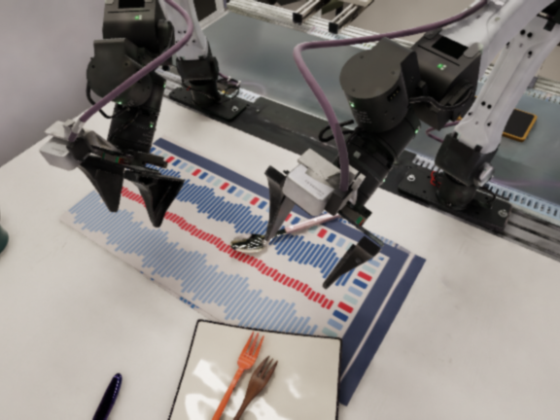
- estimated depth of the white rectangular plate at (207, 373) (meters): 0.569
- lens-to-pixel (67, 275) distance (meters): 0.704
- sensor-to-pixel (224, 234) distance (meters): 0.736
